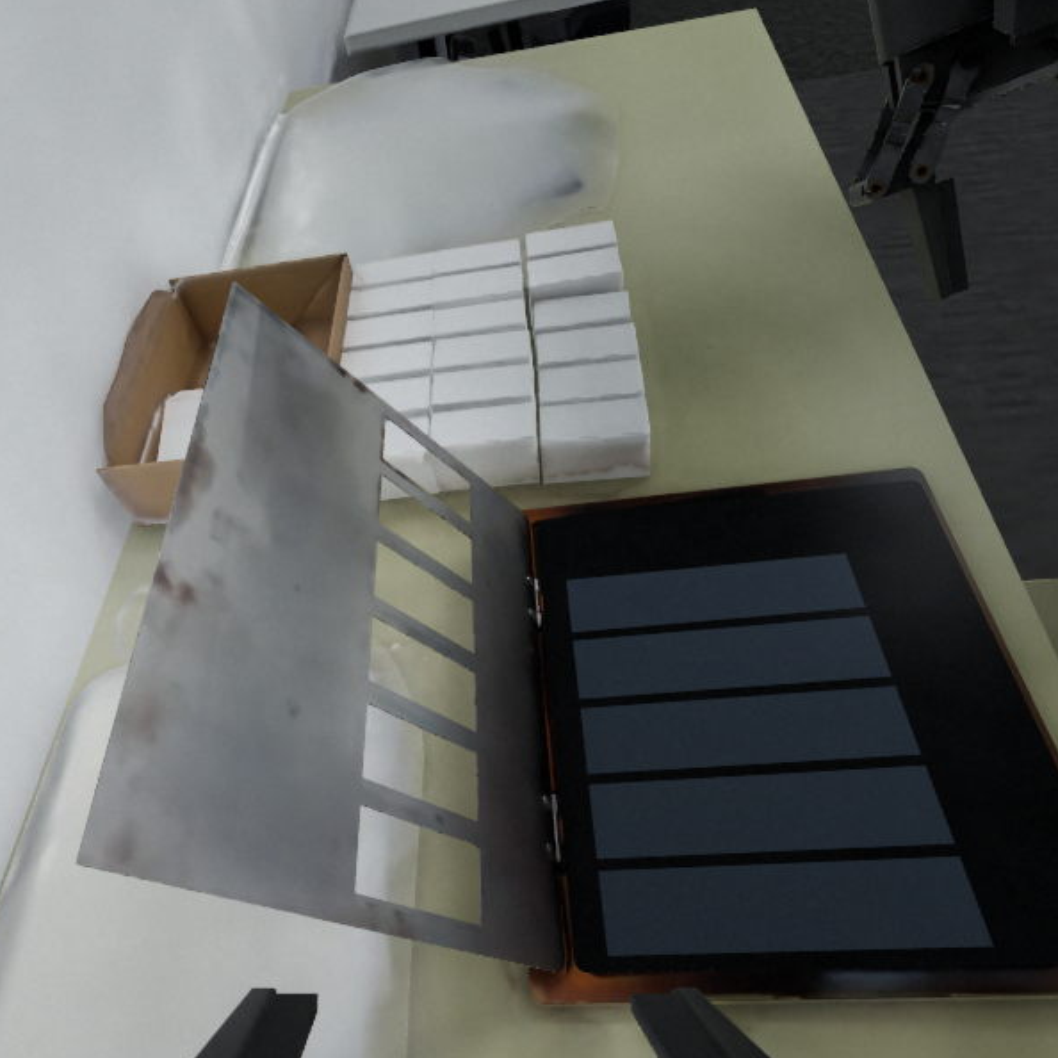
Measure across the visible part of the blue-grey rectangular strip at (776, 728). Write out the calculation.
Real span ~ 17.1 cm
Opposite edges: (584, 740), (908, 720)
Apparent span = sqrt((908 - 584)**2 + (740 - 720)**2) = 325 px
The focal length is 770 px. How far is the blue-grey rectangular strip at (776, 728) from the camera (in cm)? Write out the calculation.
Depth = focal length * real span / apparent span = 770 * 17.1 / 325 = 40.5 cm
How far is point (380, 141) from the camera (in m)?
0.913
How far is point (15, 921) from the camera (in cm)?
44.2
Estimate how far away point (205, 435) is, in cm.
33.0
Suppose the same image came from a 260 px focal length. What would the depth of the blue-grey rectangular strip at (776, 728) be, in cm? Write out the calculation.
Depth = focal length * real span / apparent span = 260 * 17.1 / 325 = 13.7 cm
